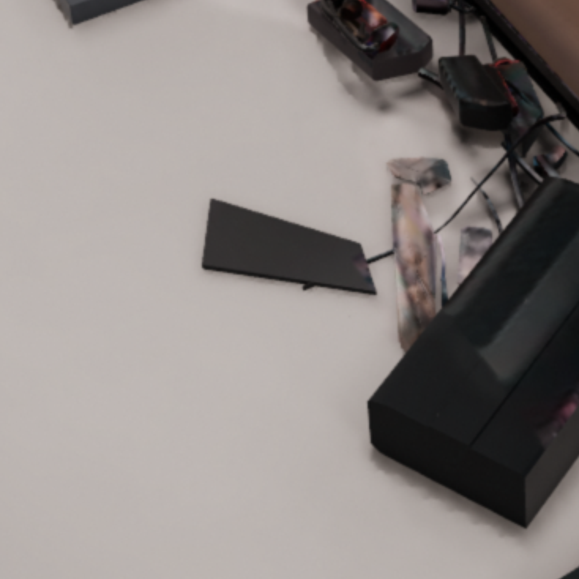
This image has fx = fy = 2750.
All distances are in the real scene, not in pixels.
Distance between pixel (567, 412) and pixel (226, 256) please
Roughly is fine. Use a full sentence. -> The actual distance between pixel (567, 412) and pixel (226, 256) is close to 1 foot.
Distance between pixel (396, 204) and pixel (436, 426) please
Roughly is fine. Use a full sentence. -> The actual distance between pixel (396, 204) and pixel (436, 426) is close to 1 foot.
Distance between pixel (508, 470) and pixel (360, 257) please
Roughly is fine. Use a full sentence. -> The actual distance between pixel (508, 470) and pixel (360, 257) is close to 1 foot.
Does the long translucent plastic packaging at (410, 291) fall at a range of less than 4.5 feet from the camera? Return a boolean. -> false
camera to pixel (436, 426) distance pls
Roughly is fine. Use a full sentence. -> Seen from the camera, pixel (436, 426) lies at a depth of 6 feet.
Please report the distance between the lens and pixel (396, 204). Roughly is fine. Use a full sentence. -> Measured from the camera, pixel (396, 204) is 6 feet away.
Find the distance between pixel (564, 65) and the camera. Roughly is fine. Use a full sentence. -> The camera is separated from pixel (564, 65) by 7 feet.
